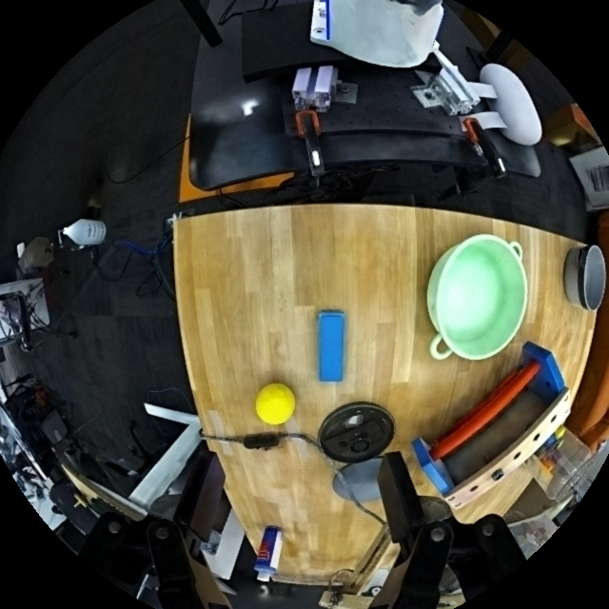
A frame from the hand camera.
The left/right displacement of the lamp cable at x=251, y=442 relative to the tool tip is 3.4 in to the left.
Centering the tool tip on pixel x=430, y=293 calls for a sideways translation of 6.1 in to the right.
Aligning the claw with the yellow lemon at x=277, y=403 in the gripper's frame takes 1.3 in to the left and 4.0 in down.
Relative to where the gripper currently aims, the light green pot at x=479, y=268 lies 9.8 in to the right and 2.8 in up.
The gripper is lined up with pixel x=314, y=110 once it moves 0.6 in to the right and 11.1 in up.
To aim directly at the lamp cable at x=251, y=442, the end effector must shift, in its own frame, down.
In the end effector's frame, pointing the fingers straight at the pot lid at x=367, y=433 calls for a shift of 3.7 in to the right and 6.6 in down.
